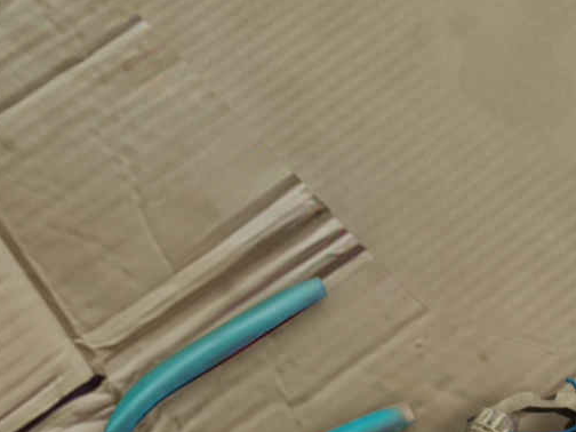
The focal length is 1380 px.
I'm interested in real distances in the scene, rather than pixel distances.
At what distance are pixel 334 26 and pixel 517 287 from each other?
0.178 m

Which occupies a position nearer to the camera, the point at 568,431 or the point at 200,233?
the point at 568,431

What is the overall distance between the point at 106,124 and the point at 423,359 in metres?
0.215

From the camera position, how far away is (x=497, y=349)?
0.749 meters

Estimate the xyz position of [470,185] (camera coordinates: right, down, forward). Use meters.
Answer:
(0.101, -0.017, 0.763)

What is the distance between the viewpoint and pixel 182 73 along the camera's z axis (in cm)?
76.4

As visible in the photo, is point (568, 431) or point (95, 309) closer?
point (568, 431)

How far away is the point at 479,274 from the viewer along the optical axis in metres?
0.755

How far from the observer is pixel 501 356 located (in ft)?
2.456

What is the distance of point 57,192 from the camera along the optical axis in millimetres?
749

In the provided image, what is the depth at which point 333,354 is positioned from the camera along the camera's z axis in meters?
0.743

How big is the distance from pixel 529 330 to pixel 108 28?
0.285 metres

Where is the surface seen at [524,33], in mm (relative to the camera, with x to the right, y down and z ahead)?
(134, -104, 779)

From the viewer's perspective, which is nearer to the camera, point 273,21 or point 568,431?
point 568,431

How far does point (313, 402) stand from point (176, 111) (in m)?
0.176

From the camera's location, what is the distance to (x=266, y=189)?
75.6 centimetres

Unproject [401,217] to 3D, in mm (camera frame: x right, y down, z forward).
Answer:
(63, 1, 758)

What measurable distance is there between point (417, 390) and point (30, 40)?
0.933 feet

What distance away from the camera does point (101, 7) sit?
76.7cm

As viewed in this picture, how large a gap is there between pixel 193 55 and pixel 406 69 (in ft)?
0.389

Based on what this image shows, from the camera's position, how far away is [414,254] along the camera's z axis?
2.476 feet
